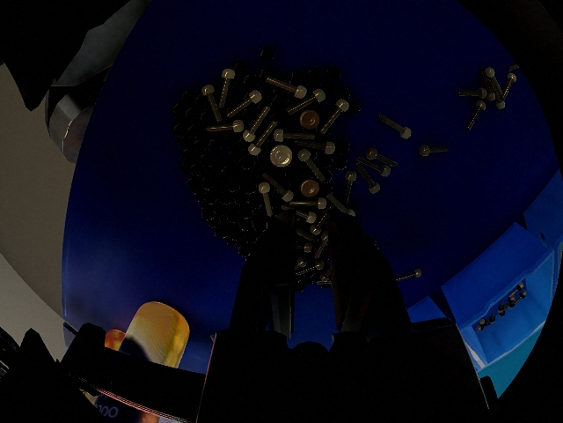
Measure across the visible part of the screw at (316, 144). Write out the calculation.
Physical size ≈ 2.0 cm
Opposite edges: (294, 141), (334, 148)
Size in pixels = √((334 − 294)² + (148 − 141)²) = 41 px
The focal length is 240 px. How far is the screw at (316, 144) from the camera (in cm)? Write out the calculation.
Depth = focal length × physical size / size in pixels = 240 × 2.0 / 41 = 11.7 cm
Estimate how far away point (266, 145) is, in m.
0.123
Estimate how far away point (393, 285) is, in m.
0.062
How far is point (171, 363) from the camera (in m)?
0.157
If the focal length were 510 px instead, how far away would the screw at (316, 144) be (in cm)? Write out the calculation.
Depth = focal length × physical size / size in pixels = 510 × 2.0 / 41 = 24.9 cm
